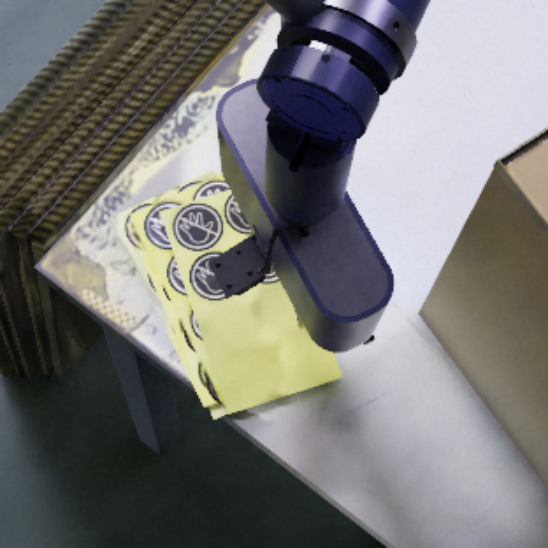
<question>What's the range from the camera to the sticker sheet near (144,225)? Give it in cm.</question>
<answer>103.3 cm.</answer>
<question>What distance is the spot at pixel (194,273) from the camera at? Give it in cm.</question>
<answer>102.0 cm.</answer>
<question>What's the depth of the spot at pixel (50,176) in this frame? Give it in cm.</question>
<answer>104.2 cm.</answer>
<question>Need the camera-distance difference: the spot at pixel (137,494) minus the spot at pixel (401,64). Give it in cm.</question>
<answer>105.9 cm.</answer>
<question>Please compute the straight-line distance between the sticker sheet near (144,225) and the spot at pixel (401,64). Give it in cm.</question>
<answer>42.5 cm.</answer>
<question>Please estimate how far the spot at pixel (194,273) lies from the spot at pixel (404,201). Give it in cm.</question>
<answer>17.6 cm.</answer>
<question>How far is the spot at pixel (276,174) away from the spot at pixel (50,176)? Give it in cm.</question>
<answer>38.4 cm.</answer>
